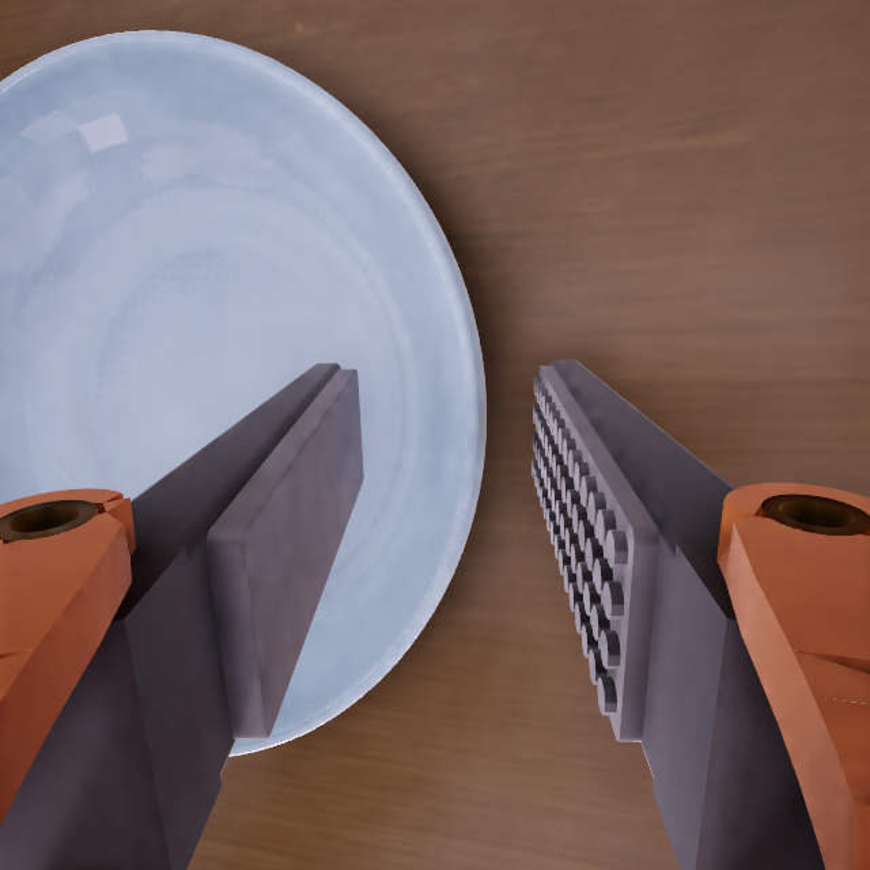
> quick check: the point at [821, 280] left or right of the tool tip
right
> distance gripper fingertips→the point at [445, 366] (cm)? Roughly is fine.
about 2 cm
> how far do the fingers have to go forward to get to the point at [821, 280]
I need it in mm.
about 16 mm
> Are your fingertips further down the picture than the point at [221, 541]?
no
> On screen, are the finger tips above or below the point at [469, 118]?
below
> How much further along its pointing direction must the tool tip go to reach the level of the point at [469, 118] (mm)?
about 39 mm
